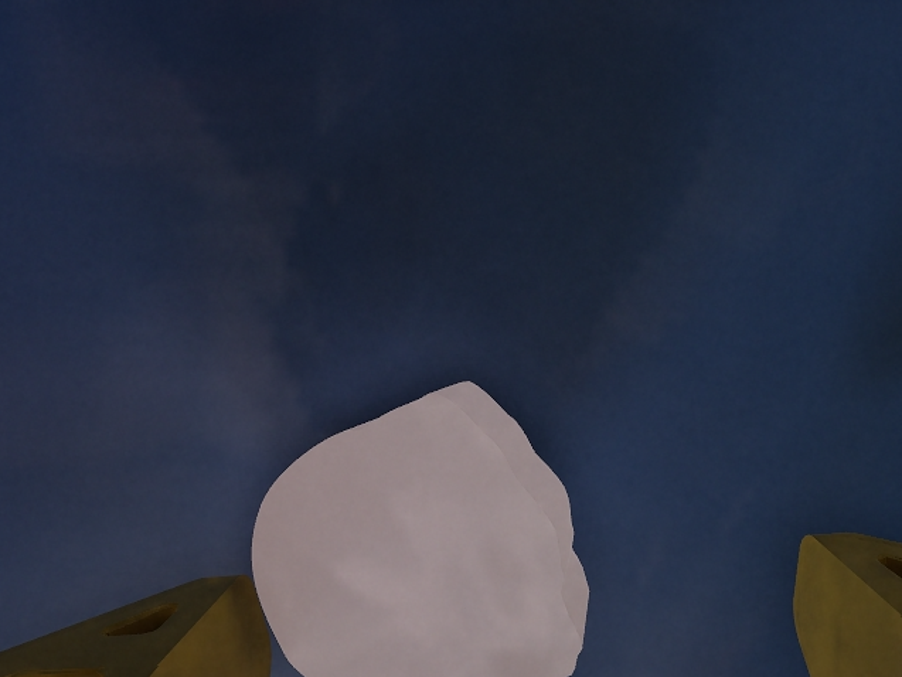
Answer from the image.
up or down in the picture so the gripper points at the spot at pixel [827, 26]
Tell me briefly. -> Up.
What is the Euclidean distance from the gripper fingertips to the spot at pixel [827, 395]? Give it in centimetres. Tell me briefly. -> Roughly 4.2 cm.
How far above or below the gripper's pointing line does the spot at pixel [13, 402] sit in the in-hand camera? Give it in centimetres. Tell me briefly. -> Just 2.1 cm up.
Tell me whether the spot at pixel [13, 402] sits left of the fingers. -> yes
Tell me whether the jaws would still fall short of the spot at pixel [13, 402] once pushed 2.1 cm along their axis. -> no
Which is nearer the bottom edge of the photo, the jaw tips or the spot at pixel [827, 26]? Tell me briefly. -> The jaw tips are nearer the bottom of the photo than the spot at pixel [827, 26].
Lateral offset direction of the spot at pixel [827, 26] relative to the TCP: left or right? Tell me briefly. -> Right, as far as I can tell.
